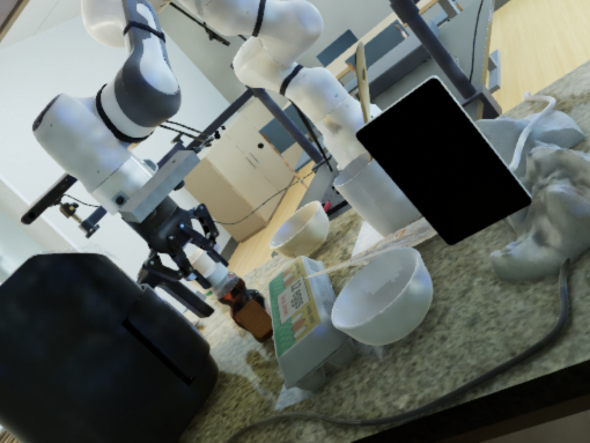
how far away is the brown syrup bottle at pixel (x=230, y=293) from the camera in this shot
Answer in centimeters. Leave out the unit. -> 91.8
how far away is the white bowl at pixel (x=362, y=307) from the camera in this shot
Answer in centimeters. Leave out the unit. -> 73.5
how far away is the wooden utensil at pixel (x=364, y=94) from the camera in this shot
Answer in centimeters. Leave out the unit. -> 81.6
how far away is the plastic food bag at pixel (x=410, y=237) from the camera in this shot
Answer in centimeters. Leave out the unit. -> 71.5
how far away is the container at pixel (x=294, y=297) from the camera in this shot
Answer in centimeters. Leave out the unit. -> 82.3
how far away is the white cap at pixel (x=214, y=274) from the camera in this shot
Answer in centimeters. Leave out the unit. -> 91.2
